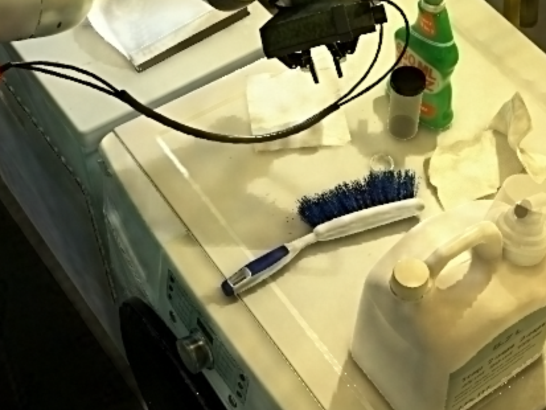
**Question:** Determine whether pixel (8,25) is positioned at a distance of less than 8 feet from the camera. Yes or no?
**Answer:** yes

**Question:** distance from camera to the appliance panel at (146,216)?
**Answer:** 4.5 feet

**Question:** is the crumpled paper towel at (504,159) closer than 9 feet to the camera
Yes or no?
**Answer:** yes

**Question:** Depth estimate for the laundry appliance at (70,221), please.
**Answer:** 6.6 feet

